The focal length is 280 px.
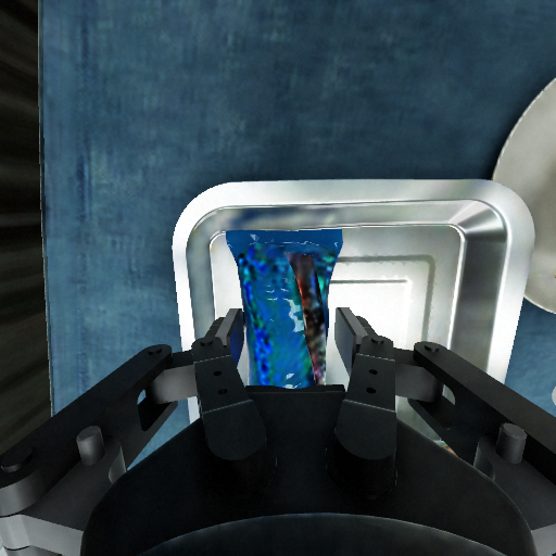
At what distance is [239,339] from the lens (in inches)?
5.61

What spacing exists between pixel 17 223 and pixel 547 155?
380 millimetres

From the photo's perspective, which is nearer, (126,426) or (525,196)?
(126,426)

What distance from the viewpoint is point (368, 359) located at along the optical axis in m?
0.088

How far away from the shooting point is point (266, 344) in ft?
0.469

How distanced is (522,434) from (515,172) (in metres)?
0.139

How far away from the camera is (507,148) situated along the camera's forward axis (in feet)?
0.449

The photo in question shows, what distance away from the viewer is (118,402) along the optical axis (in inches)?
3.17

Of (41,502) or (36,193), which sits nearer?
(41,502)

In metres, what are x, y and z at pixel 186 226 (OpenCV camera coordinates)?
(-0.046, -0.026, 0.139)

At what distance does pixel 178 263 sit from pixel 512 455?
5.55 inches

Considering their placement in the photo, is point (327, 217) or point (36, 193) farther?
point (36, 193)

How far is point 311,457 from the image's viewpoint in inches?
2.42

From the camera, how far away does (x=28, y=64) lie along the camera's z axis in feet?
0.810

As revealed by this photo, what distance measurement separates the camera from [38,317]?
0.873ft

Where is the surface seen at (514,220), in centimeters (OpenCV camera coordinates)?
(11.7, -2.8, 13.8)

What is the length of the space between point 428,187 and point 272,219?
78 mm

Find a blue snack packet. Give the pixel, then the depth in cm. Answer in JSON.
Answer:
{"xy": [274, 327], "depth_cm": 13.9}
